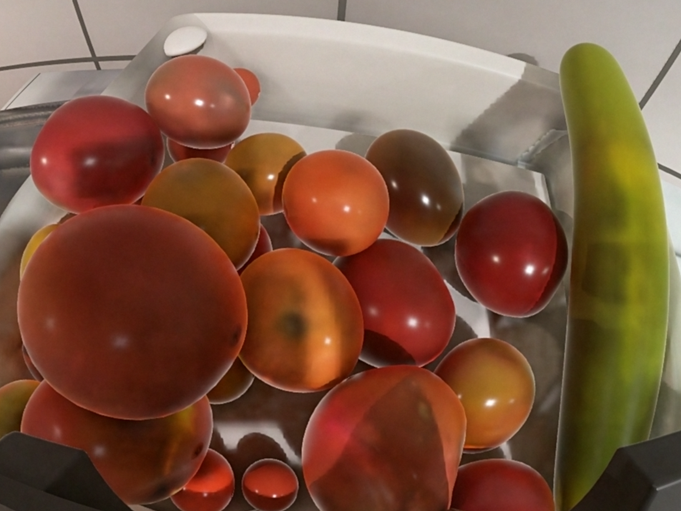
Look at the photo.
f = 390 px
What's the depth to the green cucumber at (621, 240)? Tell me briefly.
About 17.6 cm.
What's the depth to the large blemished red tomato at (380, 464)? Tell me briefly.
About 11.9 cm.
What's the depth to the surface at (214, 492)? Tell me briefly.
About 16.4 cm.
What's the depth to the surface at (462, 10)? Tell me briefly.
About 31.5 cm.
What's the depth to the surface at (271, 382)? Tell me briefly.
About 16.1 cm.
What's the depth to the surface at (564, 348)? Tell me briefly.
About 25.0 cm.
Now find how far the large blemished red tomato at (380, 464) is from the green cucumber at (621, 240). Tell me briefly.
They're about 17.0 cm apart.
